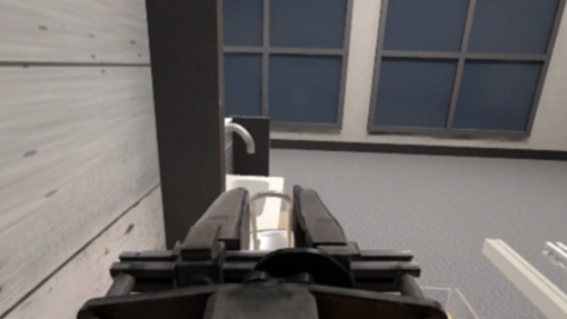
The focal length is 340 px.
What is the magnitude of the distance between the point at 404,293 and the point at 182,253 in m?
0.069

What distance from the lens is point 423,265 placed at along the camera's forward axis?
4.795 feet

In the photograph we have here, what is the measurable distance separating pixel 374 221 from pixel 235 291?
1.890 metres

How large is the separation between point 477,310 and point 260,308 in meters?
1.406

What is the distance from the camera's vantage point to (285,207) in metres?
2.024

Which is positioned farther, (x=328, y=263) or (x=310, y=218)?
(x=310, y=218)

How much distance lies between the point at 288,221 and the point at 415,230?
5.962ft

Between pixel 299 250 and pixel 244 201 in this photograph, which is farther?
pixel 244 201

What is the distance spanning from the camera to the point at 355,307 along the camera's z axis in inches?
3.47

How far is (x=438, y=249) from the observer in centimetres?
159.9

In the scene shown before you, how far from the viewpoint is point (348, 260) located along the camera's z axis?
0.102 metres

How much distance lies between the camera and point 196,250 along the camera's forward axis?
10.1 centimetres

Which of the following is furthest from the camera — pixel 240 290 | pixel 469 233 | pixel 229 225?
pixel 469 233

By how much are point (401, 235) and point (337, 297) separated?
5.860 feet

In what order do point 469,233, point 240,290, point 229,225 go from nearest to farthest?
point 240,290 → point 229,225 → point 469,233

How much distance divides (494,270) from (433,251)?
248mm

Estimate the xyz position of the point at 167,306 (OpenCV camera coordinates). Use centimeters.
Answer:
(-3.1, 4.0, 8.7)

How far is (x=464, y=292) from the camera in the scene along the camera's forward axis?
1.282 metres

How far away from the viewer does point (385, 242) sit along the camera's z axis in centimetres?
164.3

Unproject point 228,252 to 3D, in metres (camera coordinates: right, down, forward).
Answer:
(-0.019, 0.033, 0.112)

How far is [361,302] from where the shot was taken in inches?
3.45

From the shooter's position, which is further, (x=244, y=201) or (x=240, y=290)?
(x=244, y=201)

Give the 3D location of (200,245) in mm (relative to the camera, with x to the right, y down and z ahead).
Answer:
(-26, 27, 102)
